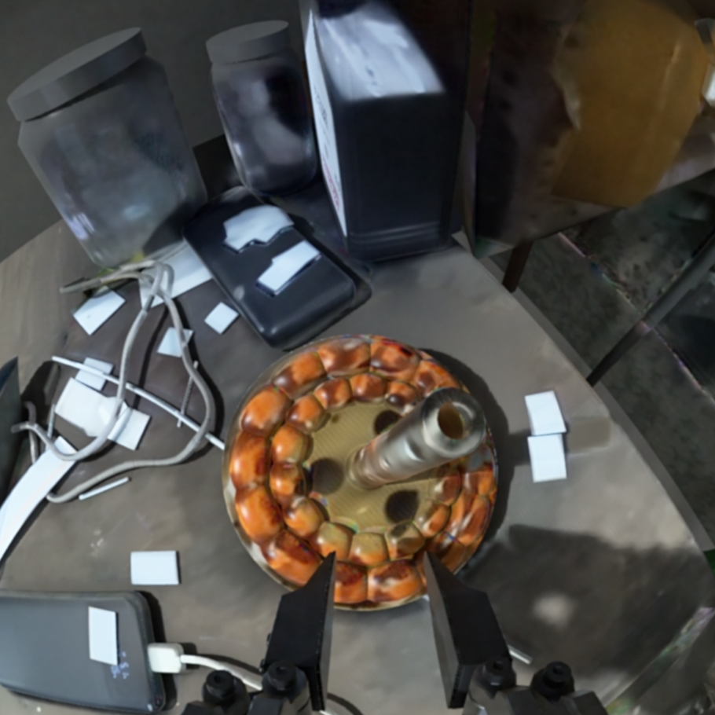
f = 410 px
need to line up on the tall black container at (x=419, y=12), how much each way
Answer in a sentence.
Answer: In its own frame, the gripper should go toward the tall black container at (x=419, y=12) by 1.9 cm to the right and 22.1 cm up.
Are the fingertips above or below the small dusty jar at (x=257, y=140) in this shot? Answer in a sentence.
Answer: The fingertips appear below the small dusty jar at (x=257, y=140) in the shot.
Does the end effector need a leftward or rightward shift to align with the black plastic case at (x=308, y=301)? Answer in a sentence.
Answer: In the photo, the black plastic case at (x=308, y=301) is found to the left of the gripper.
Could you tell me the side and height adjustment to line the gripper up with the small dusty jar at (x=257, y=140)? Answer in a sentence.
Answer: The planar move that aligns the end effector with the small dusty jar at (x=257, y=140) is 8.5 cm to the left and 21.2 cm up.
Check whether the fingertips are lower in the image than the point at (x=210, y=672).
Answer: No.
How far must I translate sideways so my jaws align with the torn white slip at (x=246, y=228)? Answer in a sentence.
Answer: The TCP must translate sideways to align with the torn white slip at (x=246, y=228), by 9.1 cm to the left.
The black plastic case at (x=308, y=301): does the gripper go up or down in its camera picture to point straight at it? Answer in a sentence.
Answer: As shown by the wrist cam, the gripper reaches the black plastic case at (x=308, y=301) in aim by moving up.
